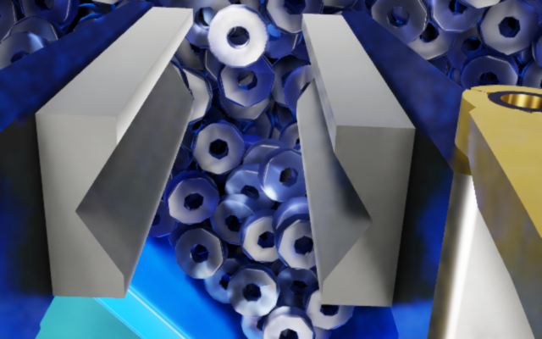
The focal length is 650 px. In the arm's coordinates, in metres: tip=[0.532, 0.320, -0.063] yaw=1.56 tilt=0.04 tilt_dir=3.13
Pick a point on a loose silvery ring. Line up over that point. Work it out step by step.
Loose silvery ring: at (258, 28)
Where the gripper would land: (249, 40)
Error right in the picture: about 0.002 m
Error up in the picture: about 0.003 m
Picture right, in the arm's axes = (cos(yaw), sin(yaw)) = (cos(1.56), sin(1.56)) = (0.011, 1.000)
Picture up, in the arm's axes = (-sin(yaw), cos(yaw)) = (-1.000, 0.011)
Move = error right * picture right + error up * picture up = 0.002 * (0.011, 1.000) + 0.003 * (-1.000, 0.011) = (-0.003, 0.002) m
New position = tip + move = (0.532, 0.320) + (-0.003, 0.002) = (0.529, 0.322) m
Length of the move = sqrt((-0.003)^2 + 0.002^2) = 0.004 m
Already lined up (within 0.02 m)? 0.004 < 0.02, so yes
